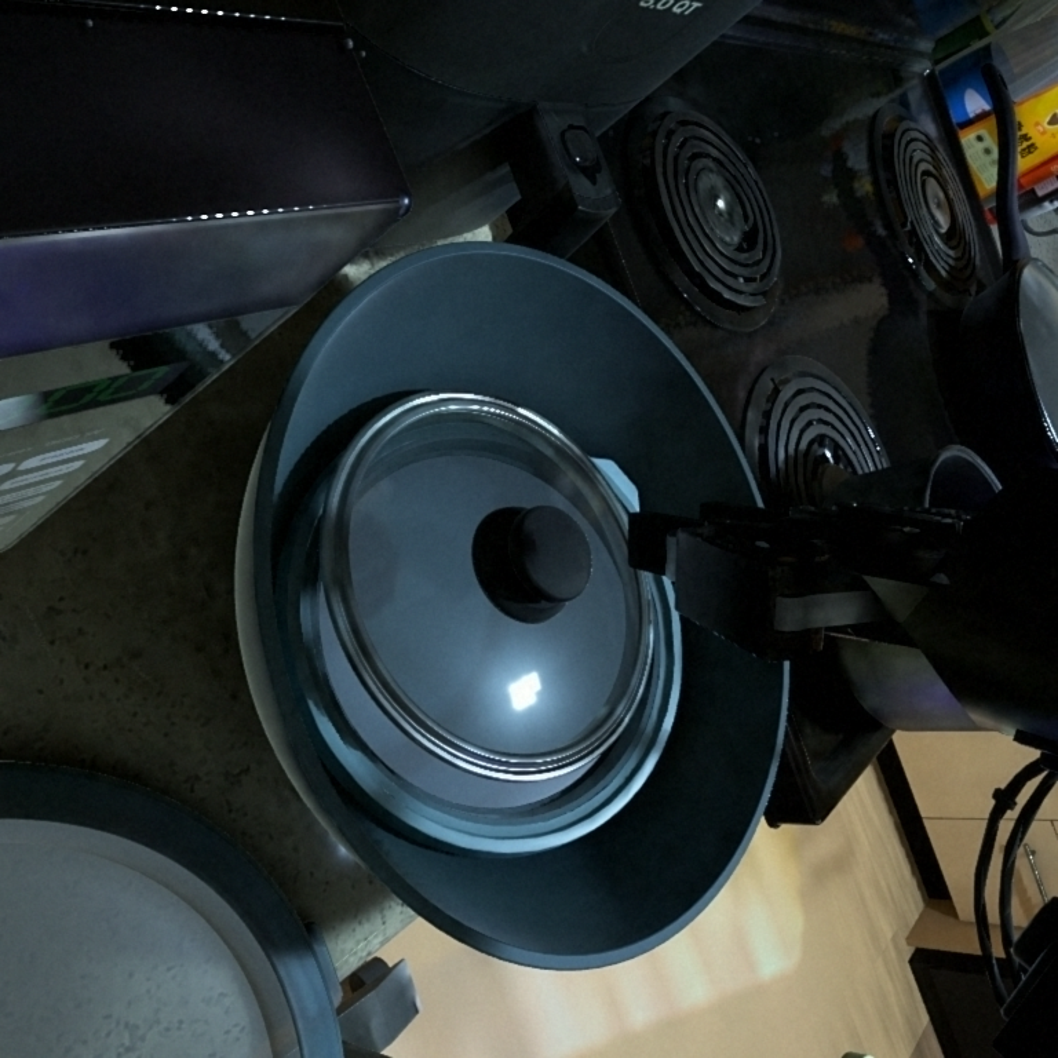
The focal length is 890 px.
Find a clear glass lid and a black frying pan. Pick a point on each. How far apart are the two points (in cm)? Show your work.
Clear glass lid: pixel (442, 515), depth: about 39.6 cm
Black frying pan: pixel (982, 357), depth: about 87.0 cm
Offset across the image: about 50.7 cm
Depth offset = 87.0 - 39.6 = 47.4 cm
Distance = sqrt(offset across the image^2 + depth offset^2) = sqrt(50.7^2 + 47.4^2) = 69.4 cm
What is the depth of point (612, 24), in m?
0.337
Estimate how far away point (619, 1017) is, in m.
1.617
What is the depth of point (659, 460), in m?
0.493
